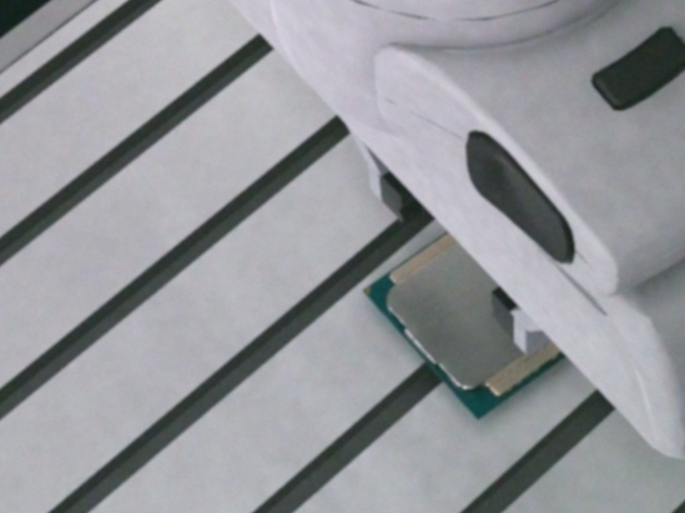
- Estimate depth: pixel (228,401). Roughly is fine. Reply in plain English.
- I'd estimate 0.62 metres.
- From the camera's point of view, is pixel (463,161) or pixel (23,438) farther away? Reply in plain English.
- Pixel (23,438) is the farther one.
- Pixel (228,401) and pixel (330,60): distance? Roughly is fine. Reply in plain English.
- Roughly 0.18 metres.
- what's the real distance pixel (23,438) to pixel (171,196)
Roughly is fine. Reply in plain English.
- Around 0.09 metres, point to point.
